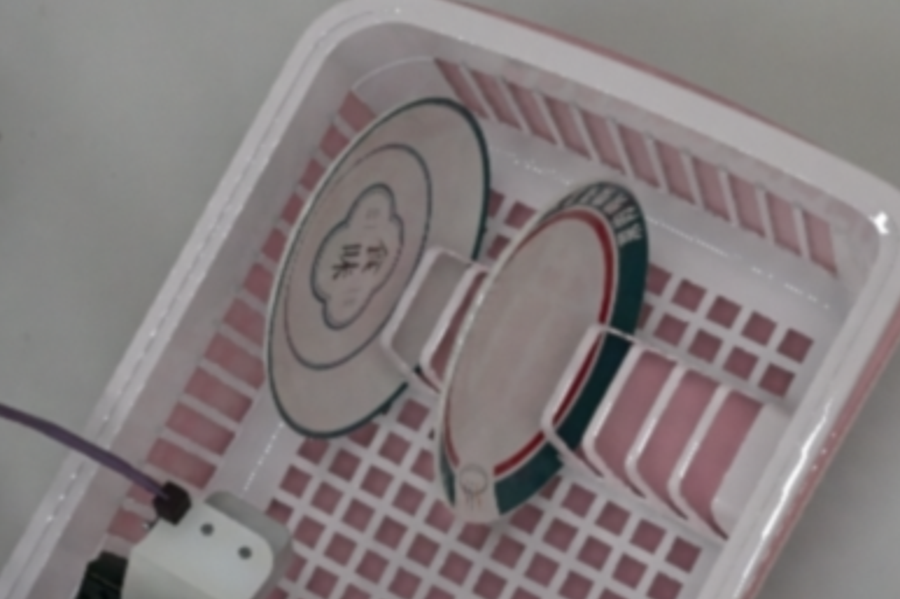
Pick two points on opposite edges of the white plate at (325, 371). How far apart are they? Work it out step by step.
True span ≈ 17.8 cm
Opposite edges: (284, 424), (461, 104)
Apparent span = sqrt((461 - 284)^2 + (424 - 104)^2) = 366 px
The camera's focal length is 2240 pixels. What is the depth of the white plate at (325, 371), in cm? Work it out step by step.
Distance = focal length * true span / apparent span = 2240 * 17.8 / 366 = 108.9 cm
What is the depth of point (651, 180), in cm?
113.1
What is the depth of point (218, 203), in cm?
106.7
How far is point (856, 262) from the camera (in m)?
1.03
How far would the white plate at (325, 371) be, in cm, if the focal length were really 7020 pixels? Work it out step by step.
Distance = focal length * true span / apparent span = 7020 * 17.8 / 366 = 341.4 cm
